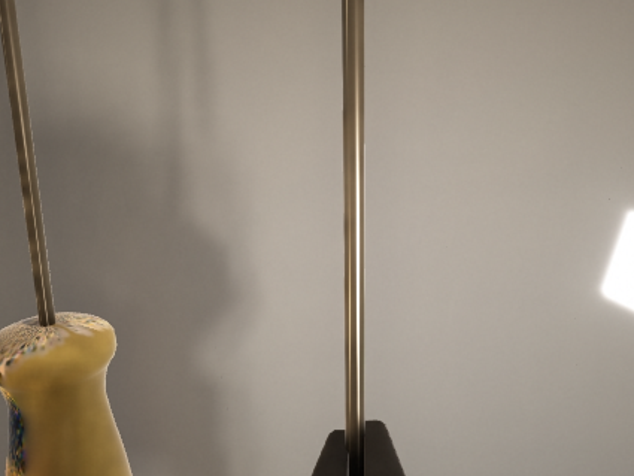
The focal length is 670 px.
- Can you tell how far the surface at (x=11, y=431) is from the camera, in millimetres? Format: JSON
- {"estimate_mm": 146}
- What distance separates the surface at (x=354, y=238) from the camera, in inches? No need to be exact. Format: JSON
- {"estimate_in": 4}
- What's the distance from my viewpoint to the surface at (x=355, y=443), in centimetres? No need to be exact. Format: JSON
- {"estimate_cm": 10}
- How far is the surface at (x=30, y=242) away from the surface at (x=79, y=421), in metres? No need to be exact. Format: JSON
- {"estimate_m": 0.04}
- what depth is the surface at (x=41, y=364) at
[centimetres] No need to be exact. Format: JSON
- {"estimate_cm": 14}
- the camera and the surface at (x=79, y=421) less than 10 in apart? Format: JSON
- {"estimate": true}
